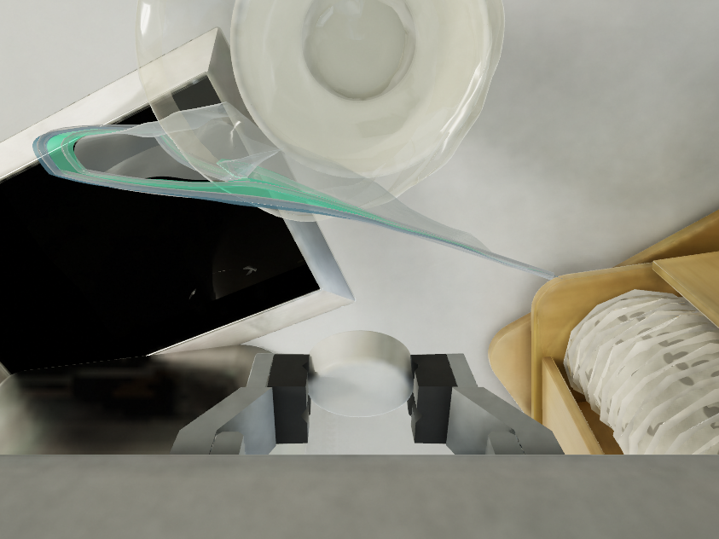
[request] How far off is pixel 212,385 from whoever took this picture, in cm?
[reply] Around 32.1 cm.
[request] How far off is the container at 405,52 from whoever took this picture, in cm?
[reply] Around 23.9 cm.
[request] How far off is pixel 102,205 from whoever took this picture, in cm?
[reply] Around 52.7 cm.
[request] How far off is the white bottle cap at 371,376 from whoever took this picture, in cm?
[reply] Around 12.6 cm.
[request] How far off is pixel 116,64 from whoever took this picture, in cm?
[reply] Around 27.6 cm.
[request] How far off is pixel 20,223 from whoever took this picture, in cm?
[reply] Around 56.0 cm.
